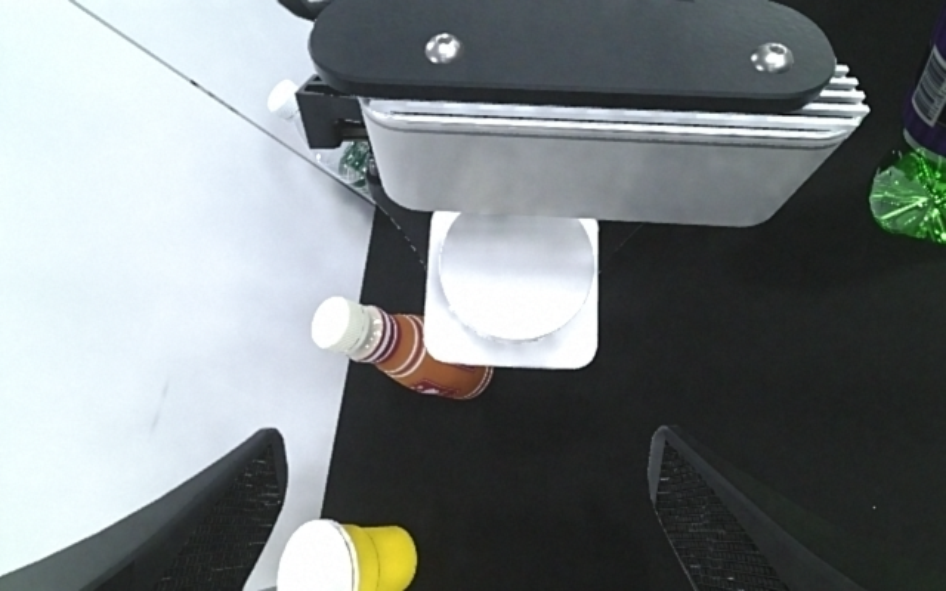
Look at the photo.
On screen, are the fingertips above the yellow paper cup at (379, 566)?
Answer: Yes.
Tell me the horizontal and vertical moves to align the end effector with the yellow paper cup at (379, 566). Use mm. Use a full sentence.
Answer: Getting the TCP in line with the yellow paper cup at (379, 566) takes 66 millimeters left and 211 millimeters down.
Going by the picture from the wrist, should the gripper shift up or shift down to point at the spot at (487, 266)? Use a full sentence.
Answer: Judging by the wrist camera, the tool tip reaches alignment with the spot at (487, 266) by moving up.
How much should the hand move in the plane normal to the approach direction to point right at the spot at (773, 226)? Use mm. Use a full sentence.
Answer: To line the gripper up with the spot at (773, 226) in its own frame, it should move 213 millimeters right and 33 millimeters up.
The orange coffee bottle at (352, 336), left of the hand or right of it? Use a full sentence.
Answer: To reach the orange coffee bottle at (352, 336), the hand has to go left.
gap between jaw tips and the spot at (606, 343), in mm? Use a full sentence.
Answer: Distance from the claw tips to the spot at (606, 343) is estimated at 243 millimeters.
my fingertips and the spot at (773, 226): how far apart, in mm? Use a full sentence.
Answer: The spot at (773, 226) is located 294 millimeters from the end effector's fingertips.
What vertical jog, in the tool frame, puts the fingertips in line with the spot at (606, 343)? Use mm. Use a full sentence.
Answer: The up/down move of the end effector in its own frame that lines it up with the spot at (606, 343) is 59 millimeters down.
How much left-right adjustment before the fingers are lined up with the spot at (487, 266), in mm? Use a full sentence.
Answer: With respect to the gripper tips, the lateral displacement of the spot at (487, 266) is 5 millimeters right.
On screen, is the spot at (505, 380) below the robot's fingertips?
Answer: No.
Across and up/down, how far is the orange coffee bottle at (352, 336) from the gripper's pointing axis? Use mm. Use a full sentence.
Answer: The alignment correction needed for the orange coffee bottle at (352, 336) in the gripper's frame is 69 millimeters left and 24 millimeters down.
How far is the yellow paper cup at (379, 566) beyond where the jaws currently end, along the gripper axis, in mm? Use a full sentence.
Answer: The remaining forward travel before the fingers are even with the yellow paper cup at (379, 566) is 148 millimeters.
